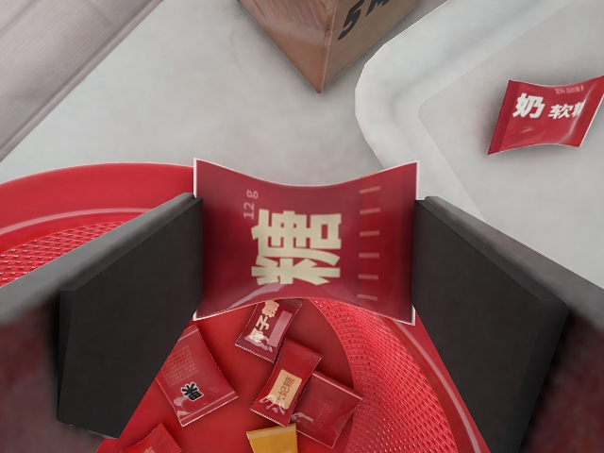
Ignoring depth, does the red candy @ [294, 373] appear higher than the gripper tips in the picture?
No
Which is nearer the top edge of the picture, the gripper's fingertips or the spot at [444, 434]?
The gripper's fingertips
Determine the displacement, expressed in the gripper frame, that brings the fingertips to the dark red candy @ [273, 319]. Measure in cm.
Left 2.8 cm, down 10.8 cm, forward 10.5 cm
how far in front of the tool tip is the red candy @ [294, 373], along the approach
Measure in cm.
9.4 cm
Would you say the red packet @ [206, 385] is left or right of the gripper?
Left
